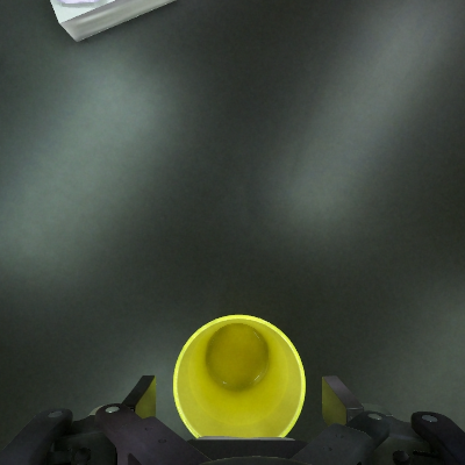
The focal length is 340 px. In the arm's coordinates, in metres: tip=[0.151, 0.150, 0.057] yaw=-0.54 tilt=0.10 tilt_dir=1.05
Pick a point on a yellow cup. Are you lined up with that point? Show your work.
Yellow cup: at (250, 394)
Where the gripper would land: (236, 353)
Offset right in the image ≈ 0.011 m
Offset up in the image ≈ -0.027 m
Image right, in the arm's axes = (cos(yaw), sin(yaw)) = (cos(-0.54), sin(-0.54)) = (0.858, -0.514)
Image up, in the arm's axes = (-sin(yaw), cos(yaw)) = (0.514, 0.858)
Move = offset right × image right + offset up × image up = 0.011 × (0.858, -0.514) + (-0.027) × (0.514, 0.858) = (-0.004, -0.029) m
Goal = tip + move = (0.151, 0.150) + (-0.004, -0.029) = (0.147, 0.121) m
Length of the move = √((-0.004)² + (-0.029)²) = 0.029 m
Lined up (within 0.02 m)? 0.029 ≥ 0.02, so no
